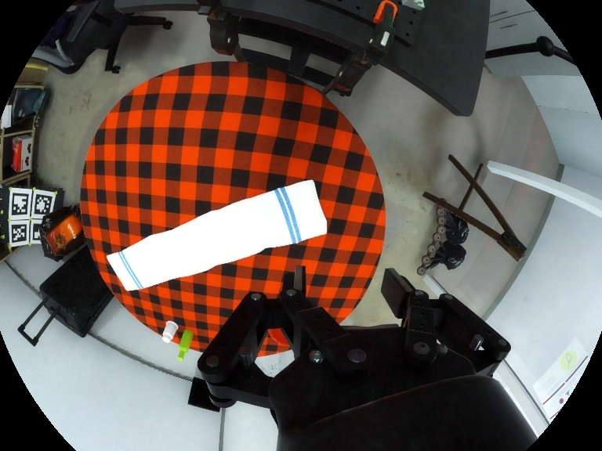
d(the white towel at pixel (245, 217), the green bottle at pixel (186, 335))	0.472 m
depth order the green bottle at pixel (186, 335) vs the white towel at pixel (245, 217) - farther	the green bottle
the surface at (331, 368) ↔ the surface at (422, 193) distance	1.529 m
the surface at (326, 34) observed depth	0.208 m
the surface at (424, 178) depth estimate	1.294 m
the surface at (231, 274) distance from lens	0.548 m
